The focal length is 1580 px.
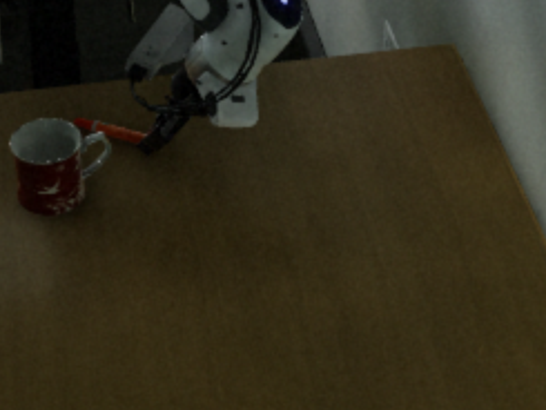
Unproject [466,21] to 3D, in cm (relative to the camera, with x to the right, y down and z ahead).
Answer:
(28.9, -27.4, 234.6)

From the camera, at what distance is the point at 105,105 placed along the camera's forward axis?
2289mm

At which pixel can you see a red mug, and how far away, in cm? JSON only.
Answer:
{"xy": [59, 152], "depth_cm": 214.8}

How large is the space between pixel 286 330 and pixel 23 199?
414 mm

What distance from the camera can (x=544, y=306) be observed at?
199.7cm

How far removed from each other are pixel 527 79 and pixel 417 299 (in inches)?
13.51

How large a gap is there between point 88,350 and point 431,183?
0.541 meters

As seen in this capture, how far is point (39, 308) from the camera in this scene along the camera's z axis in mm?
1988

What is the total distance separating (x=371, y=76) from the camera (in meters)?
2.346

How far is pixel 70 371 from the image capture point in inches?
75.27

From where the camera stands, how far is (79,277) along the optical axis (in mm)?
2029

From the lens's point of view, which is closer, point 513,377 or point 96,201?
point 513,377

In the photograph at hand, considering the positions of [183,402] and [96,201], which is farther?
[96,201]

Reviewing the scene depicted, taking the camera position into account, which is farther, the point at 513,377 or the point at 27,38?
the point at 27,38

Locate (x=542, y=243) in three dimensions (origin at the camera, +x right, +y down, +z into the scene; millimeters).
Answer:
(356, 52, 2082)

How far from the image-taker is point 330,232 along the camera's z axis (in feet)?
6.872

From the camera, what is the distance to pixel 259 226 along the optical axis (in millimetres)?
2103

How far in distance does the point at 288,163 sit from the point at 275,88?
17.1 centimetres
